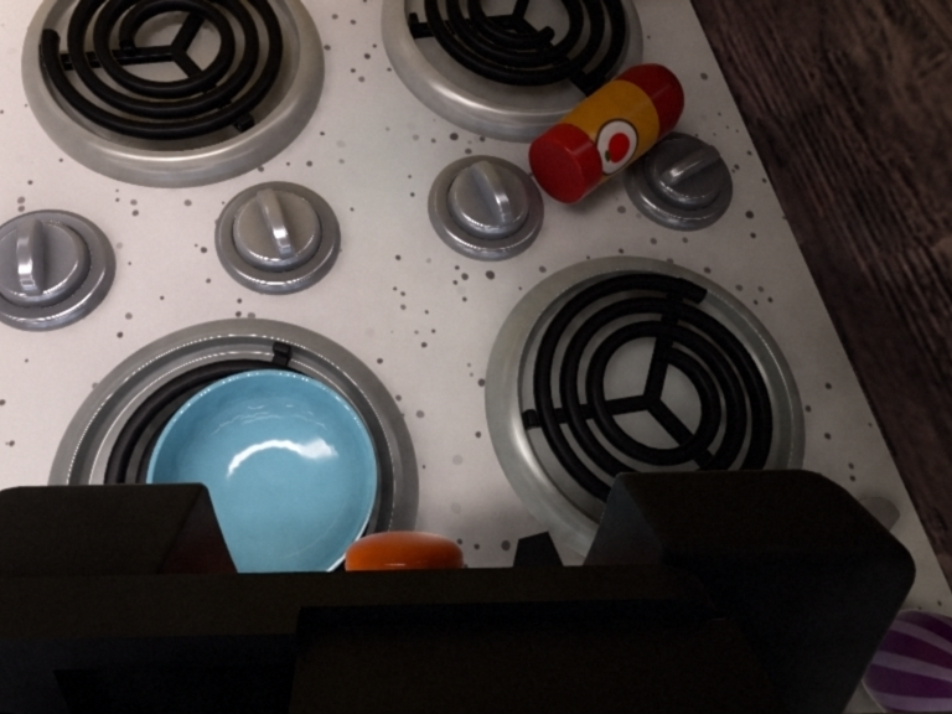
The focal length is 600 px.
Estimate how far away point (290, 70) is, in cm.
29.0
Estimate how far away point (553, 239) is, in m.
0.28
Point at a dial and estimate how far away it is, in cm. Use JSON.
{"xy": [24, 264], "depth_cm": 23.0}
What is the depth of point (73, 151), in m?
0.26
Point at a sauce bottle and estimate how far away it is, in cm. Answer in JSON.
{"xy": [630, 132], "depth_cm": 26.1}
